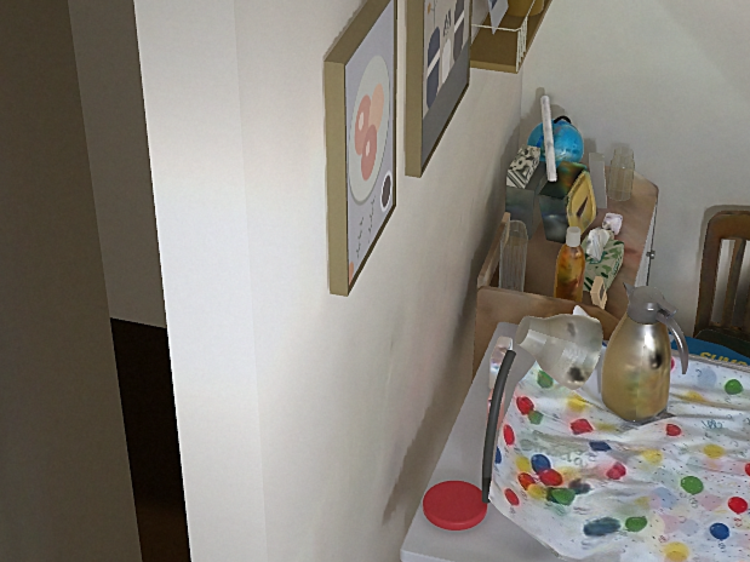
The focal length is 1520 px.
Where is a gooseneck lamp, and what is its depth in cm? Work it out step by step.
Position in the image: (560, 344)
Edges: (515, 337), (598, 357)
Size in pixels = √((598 − 515)² + (357 − 337)²) = 85 px
True size ≈ 15.5 cm
Distance = focal length × true size ÷ size in pixels = 1520 × 15.5 ÷ 85 = 277.2 cm
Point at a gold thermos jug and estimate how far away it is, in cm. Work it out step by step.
Position in the image: (650, 368)
Edges: (602, 364), (685, 373)
Size in pixels = √((685 − 602)² + (373 − 364)²) = 83 px
True size ≈ 17.4 cm
Distance = focal length × true size ÷ size in pixels = 1520 × 17.4 ÷ 83 = 318.7 cm
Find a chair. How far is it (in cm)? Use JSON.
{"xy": [736, 336], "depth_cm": 391.6}
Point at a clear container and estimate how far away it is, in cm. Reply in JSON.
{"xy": [516, 251], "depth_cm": 331.6}
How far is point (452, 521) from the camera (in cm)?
283.1
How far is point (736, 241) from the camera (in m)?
3.781
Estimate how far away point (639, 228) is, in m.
3.669
